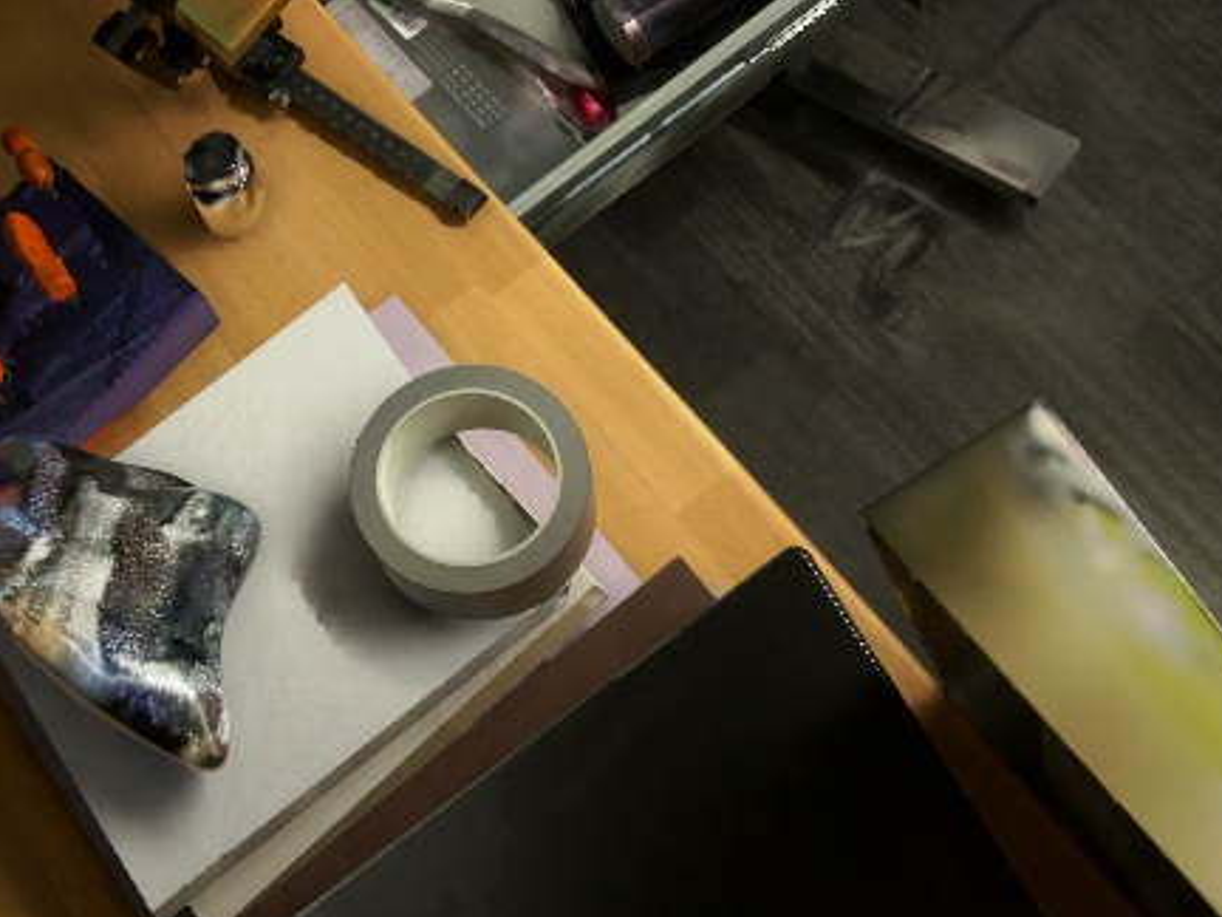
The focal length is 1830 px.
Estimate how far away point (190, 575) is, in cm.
80.6
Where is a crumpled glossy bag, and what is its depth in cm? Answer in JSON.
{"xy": [131, 570], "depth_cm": 79.8}
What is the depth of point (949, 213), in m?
1.915
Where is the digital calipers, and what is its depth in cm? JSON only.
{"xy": [267, 52], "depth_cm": 101.5}
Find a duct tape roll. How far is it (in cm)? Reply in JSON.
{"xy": [547, 425], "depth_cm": 78.9}
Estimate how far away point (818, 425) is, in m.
1.852
